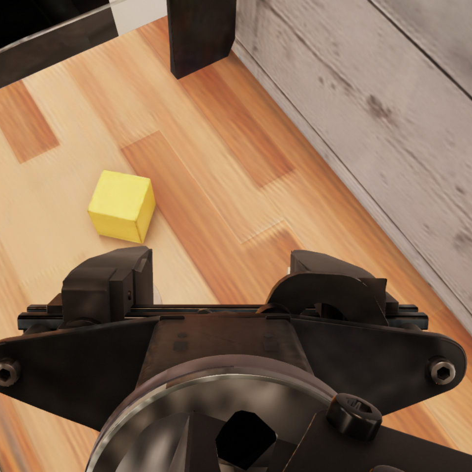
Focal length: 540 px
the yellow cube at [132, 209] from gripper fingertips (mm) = 131
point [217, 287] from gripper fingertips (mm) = 131
